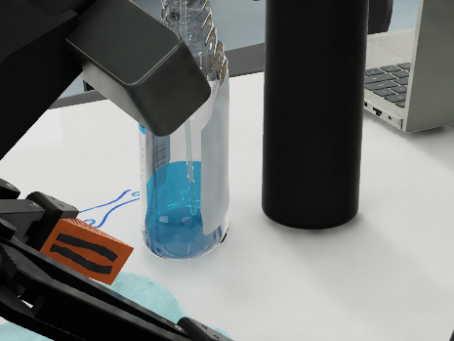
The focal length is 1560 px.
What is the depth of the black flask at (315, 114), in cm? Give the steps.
Actual span ≈ 7.5 cm
Edge pixels: (263, 113), (362, 115)
Apparent span = √((362 - 263)² + (115 - 113)²) = 99 px
Distance from the camera = focal length · actual span / apparent span = 1560 · 7.5 / 99 = 118.2 cm
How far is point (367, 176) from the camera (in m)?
1.312
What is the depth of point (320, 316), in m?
1.084
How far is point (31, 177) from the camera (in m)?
1.287
